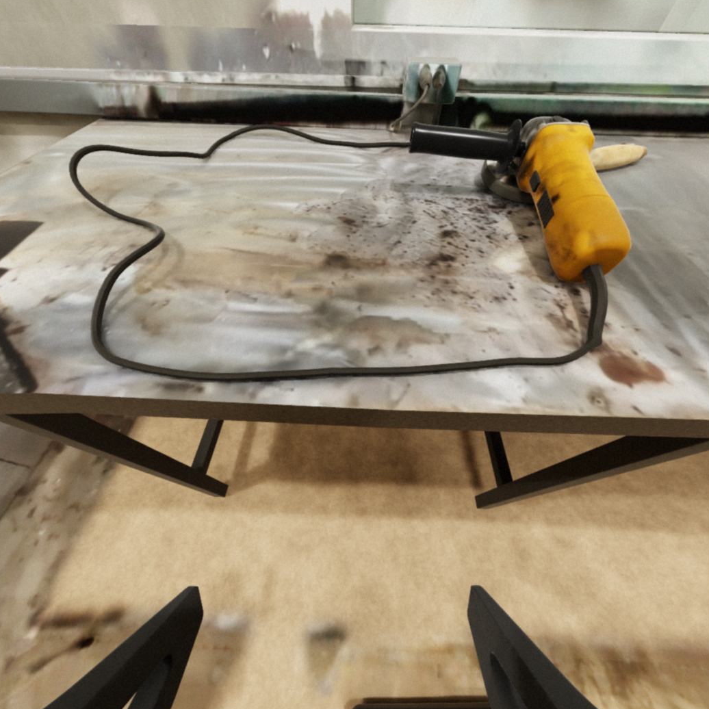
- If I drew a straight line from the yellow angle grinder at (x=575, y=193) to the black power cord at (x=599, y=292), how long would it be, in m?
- 0.118 m
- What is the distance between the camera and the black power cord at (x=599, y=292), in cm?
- 26.7 cm
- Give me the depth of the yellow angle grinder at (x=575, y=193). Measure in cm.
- 30.3 cm
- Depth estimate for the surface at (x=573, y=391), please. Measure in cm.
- 22.6 cm
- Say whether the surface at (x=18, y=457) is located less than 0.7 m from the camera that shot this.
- no
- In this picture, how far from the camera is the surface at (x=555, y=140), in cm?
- 34.6 cm
